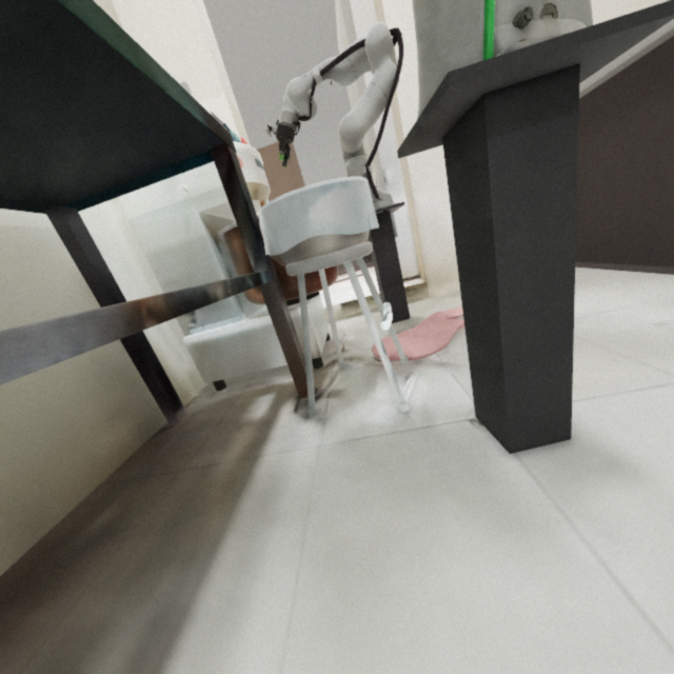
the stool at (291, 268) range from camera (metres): 0.652
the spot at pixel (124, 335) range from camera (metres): 0.256
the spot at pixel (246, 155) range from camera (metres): 0.921
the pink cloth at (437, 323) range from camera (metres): 1.133
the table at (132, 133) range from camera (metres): 0.542
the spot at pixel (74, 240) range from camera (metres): 0.743
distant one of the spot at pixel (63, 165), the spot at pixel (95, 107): spot at pixel (63, 165)
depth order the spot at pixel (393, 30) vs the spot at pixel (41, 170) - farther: spot at pixel (393, 30)
